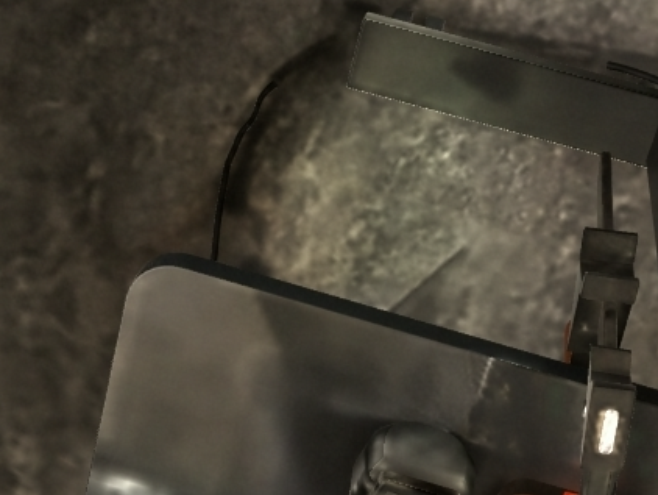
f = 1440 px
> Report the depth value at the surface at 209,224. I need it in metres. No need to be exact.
about 1.4 m
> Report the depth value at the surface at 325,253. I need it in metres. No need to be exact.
about 1.4 m
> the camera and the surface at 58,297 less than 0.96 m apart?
no
